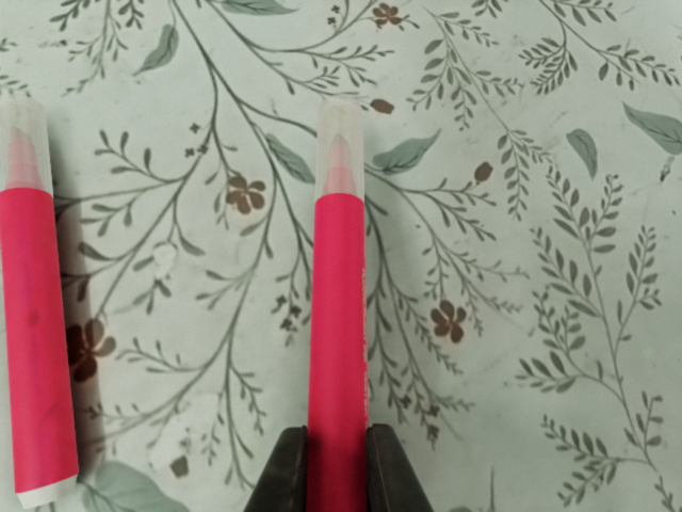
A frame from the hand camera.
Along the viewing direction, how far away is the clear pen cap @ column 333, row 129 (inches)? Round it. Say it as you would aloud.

five inches

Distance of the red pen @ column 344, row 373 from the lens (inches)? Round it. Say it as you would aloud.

four inches

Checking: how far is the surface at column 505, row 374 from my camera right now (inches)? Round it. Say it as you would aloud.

six inches

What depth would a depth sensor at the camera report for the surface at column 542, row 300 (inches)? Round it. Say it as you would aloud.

six inches

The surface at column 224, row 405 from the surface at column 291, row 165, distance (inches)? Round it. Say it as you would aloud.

four inches

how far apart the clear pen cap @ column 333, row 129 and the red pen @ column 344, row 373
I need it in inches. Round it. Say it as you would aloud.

three inches

